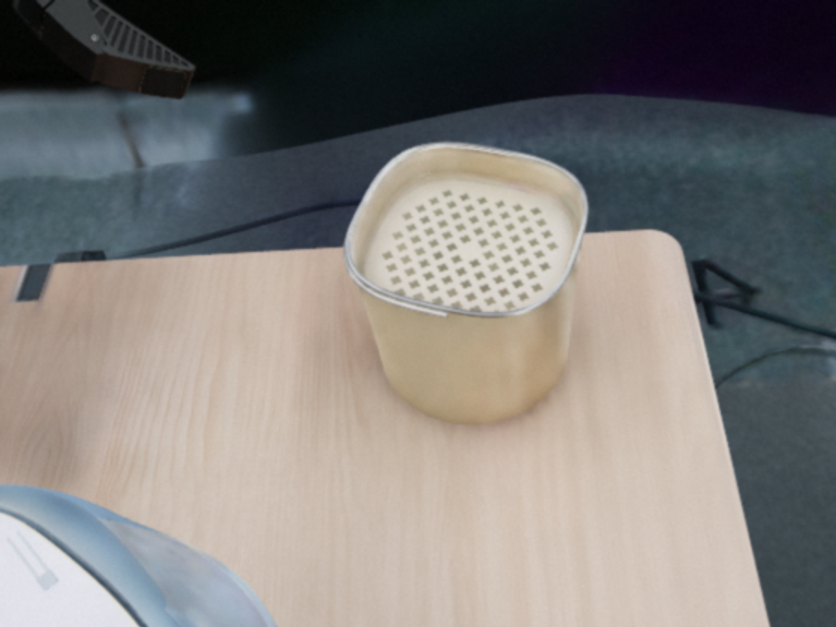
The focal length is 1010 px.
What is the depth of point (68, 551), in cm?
37.9
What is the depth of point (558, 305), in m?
0.63
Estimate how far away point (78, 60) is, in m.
0.54
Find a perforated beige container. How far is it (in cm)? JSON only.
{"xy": [381, 210], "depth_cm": 68.0}
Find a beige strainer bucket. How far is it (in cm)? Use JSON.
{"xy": [499, 375], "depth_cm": 65.1}
